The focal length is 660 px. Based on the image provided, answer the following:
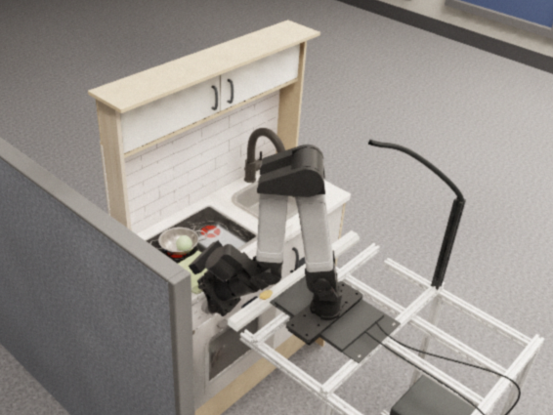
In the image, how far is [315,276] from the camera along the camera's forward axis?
1.370 meters

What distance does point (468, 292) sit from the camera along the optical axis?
2.533 metres

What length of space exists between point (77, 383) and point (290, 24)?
113.5 cm

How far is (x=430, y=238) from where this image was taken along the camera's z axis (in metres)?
2.791

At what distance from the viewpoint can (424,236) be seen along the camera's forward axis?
2.800m

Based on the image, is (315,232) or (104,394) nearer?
(315,232)

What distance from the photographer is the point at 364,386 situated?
2141 millimetres

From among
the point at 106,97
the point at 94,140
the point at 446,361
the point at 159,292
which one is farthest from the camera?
the point at 94,140

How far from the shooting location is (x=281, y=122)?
1941mm

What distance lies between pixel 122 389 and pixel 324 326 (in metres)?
0.537

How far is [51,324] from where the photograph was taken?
1.751 metres

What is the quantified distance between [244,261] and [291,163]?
0.257m

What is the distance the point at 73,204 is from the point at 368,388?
47.69 inches

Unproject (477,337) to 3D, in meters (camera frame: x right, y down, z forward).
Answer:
(0.716, 0.463, 2.345)

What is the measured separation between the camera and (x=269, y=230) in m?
1.317

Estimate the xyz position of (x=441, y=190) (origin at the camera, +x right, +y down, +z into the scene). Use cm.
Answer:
(77.2, -7.8, 309.0)

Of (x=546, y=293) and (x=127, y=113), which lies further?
(x=546, y=293)
